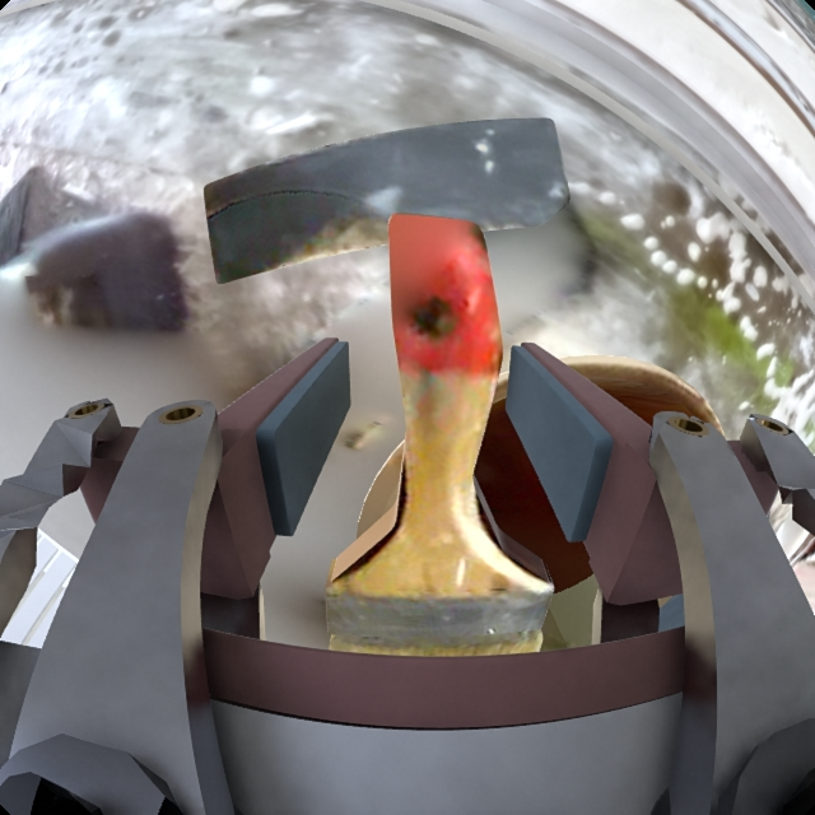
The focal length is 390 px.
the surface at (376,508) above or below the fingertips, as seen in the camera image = below
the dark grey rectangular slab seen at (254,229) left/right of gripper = left
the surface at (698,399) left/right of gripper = right
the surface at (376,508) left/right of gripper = left
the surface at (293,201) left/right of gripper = left
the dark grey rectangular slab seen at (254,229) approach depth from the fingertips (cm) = 5.1
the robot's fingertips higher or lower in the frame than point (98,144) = lower
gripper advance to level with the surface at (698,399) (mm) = 10
